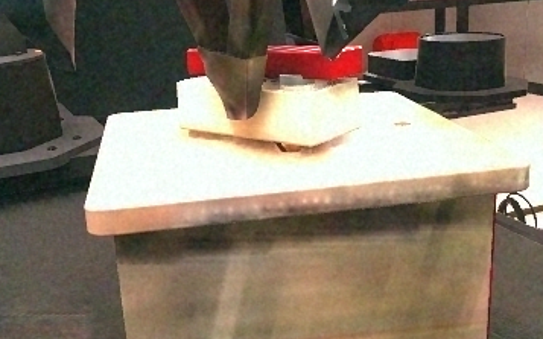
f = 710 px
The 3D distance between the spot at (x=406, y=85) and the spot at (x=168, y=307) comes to 66.5cm.
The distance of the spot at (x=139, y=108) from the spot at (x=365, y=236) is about 67.3cm.
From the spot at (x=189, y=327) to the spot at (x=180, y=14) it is 66.3cm.
